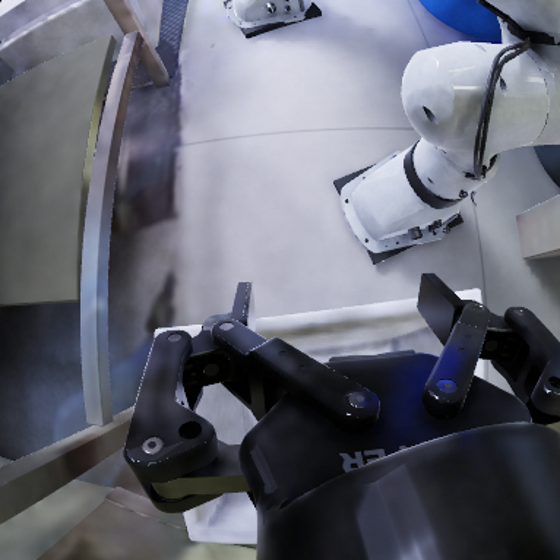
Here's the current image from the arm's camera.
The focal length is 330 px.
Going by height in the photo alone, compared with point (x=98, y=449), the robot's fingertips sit higher.
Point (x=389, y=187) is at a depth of 49.0 cm.
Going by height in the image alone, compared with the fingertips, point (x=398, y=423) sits lower.
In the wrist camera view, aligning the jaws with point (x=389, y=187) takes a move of 15.1 cm right and 0.1 cm up.
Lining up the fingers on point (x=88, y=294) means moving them 28.9 cm left and 11.4 cm down.
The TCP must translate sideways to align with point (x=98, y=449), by 25.4 cm left.
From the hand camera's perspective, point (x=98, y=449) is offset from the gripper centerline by 26.0 cm down.
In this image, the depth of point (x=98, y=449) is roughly 33.7 cm.
